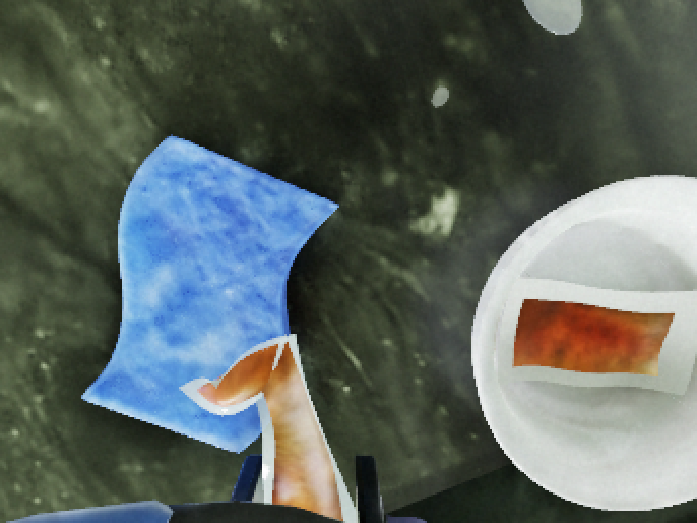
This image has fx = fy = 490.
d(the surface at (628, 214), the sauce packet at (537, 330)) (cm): 5.7
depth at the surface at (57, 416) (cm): 21.0
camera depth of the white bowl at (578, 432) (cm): 20.4
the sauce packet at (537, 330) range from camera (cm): 20.4
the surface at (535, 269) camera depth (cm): 20.7
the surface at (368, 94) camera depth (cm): 20.0
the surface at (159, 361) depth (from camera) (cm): 19.0
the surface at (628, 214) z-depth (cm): 18.9
